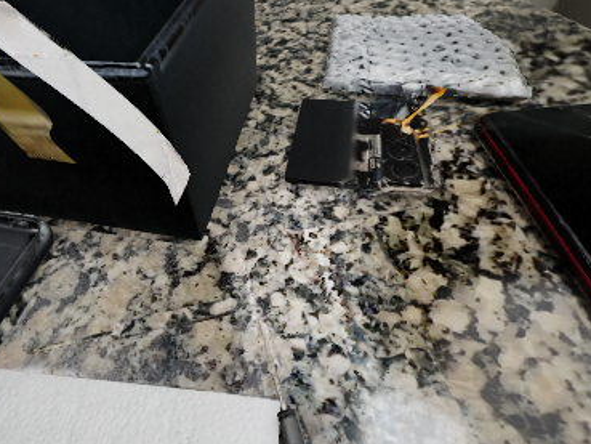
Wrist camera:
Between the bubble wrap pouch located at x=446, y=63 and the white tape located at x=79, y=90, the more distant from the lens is the bubble wrap pouch.
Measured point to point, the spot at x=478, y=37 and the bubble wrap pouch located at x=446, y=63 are 3.3 cm apart.
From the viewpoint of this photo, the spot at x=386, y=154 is 17.0 cm away.
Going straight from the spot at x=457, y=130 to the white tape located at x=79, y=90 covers 18.6 cm.
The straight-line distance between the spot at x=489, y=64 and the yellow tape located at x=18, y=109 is 24.0 cm.
